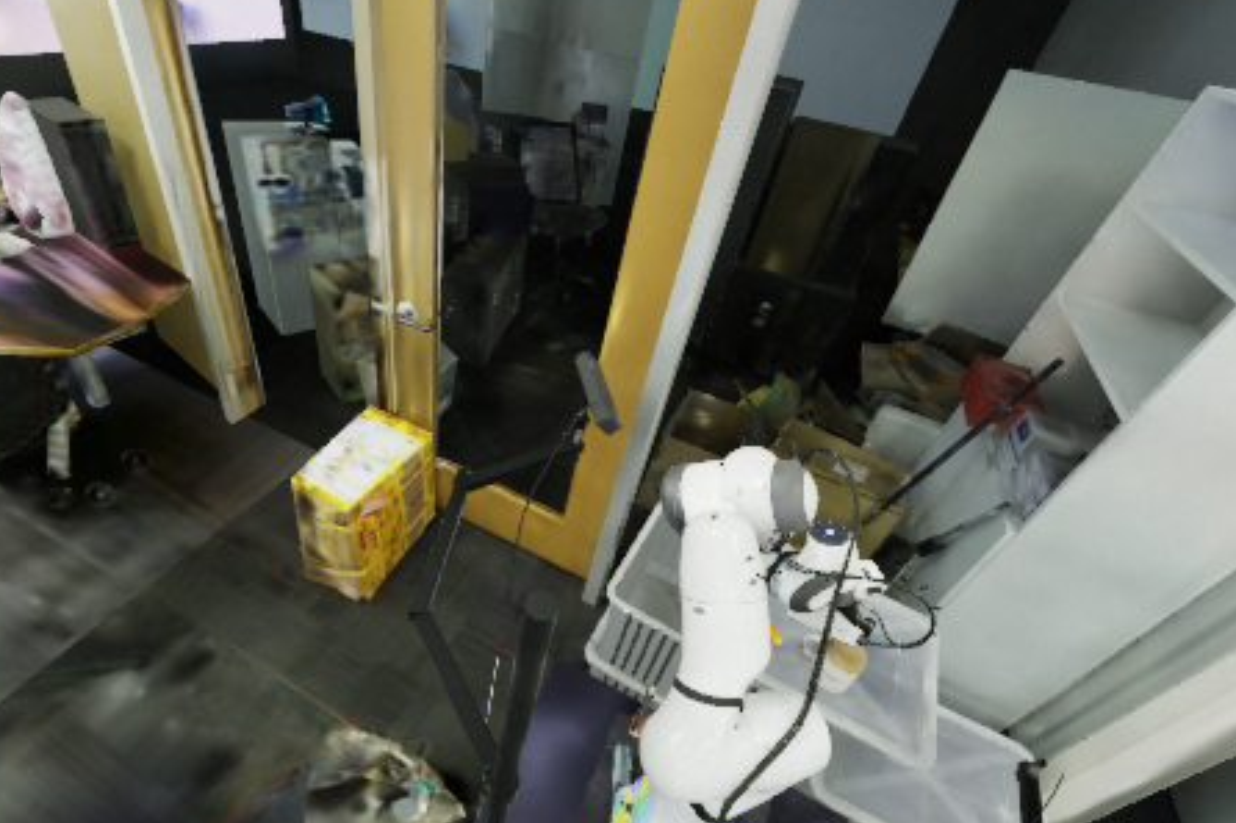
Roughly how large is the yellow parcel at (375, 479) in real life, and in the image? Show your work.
Physical span ≈ 65.0 cm
Edge pixels: (305, 571), (417, 426)
Apparent span = √((417 - 305)² + (571 - 426)²) = 183 px
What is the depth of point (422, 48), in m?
1.451
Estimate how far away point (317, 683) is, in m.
1.854
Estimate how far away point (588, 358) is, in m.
1.000
